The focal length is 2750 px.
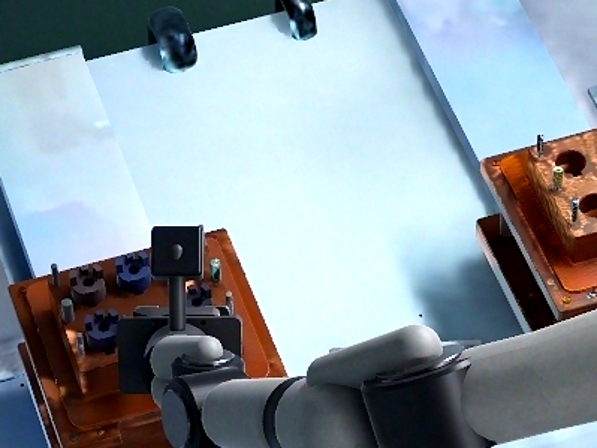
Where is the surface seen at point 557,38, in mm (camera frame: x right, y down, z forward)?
(269, -193, 2862)

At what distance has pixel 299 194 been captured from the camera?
2.728m

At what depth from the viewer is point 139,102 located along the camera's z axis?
2818 mm

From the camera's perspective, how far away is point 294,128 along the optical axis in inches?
109.75

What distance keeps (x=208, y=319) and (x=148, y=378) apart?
0.243 ft

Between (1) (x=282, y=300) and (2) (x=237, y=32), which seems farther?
(2) (x=237, y=32)

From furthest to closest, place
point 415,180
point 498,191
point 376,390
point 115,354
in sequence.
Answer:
point 415,180, point 498,191, point 115,354, point 376,390

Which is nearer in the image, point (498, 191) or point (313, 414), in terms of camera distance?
point (313, 414)

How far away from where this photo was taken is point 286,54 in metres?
2.857

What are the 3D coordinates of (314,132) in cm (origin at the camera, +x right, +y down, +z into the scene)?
(1.7, -9.2, 278.3)

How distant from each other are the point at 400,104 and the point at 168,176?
0.252 metres

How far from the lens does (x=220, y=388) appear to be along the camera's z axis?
205.2cm

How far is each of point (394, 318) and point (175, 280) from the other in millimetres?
436

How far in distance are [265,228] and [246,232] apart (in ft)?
0.065

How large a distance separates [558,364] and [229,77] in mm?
1080

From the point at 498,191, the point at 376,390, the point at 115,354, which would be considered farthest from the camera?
the point at 498,191

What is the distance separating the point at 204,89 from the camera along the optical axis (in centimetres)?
282.8

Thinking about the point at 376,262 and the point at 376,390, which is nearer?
the point at 376,390

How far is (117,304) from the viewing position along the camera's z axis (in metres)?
2.391

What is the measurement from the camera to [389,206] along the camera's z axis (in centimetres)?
271.4

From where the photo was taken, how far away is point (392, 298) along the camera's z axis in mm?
2635

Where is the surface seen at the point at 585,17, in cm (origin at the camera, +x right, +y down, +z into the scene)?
(30.1, -21.6, 288.1)

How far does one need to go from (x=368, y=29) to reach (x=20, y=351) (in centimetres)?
57.3
